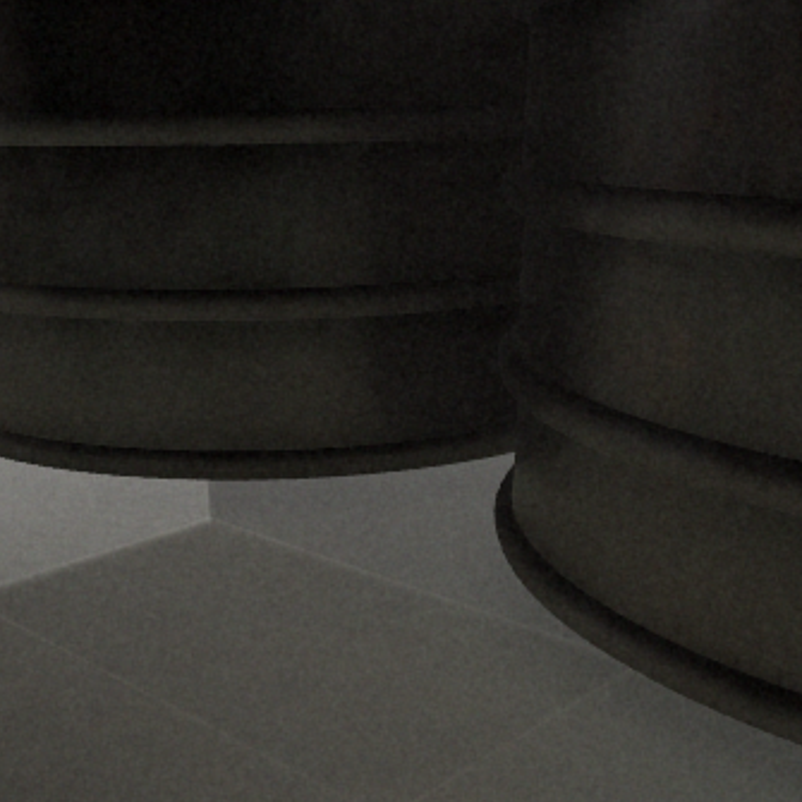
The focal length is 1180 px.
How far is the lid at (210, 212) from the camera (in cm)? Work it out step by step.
Actual size ≈ 2.6 cm
Endpoints: (210, 144), (212, 320)
Apparent size = √((212 - 210)² + (320 - 144)²) = 176 px
Distance = focal length × actual size / apparent size = 1180 × 2.6 / 176 = 17.4 cm
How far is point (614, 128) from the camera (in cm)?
11.8
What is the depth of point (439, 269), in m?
0.19
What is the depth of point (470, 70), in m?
0.18
